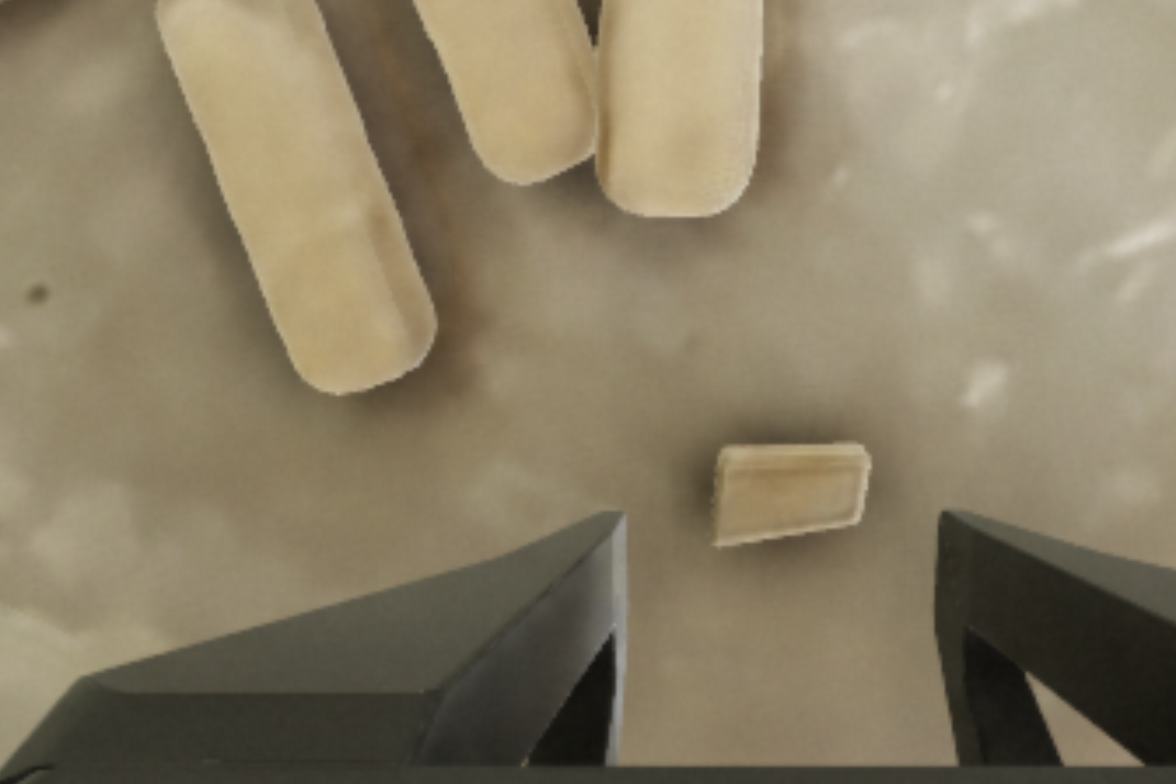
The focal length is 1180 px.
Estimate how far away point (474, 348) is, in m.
0.160
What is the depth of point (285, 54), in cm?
14.3
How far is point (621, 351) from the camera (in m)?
0.160
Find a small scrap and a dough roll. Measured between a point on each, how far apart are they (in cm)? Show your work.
Small scrap: pixel (789, 477), depth ≈ 15.0 cm
Dough roll: pixel (519, 15), depth ≈ 14.1 cm
Offset across the image ≈ 6.6 cm
Depth offset = 15.0 − 14.1 = 0.9 cm
Distance = √(offset across the image² + depth offset²) = √(6.6² + 0.9²) = 6.7 cm
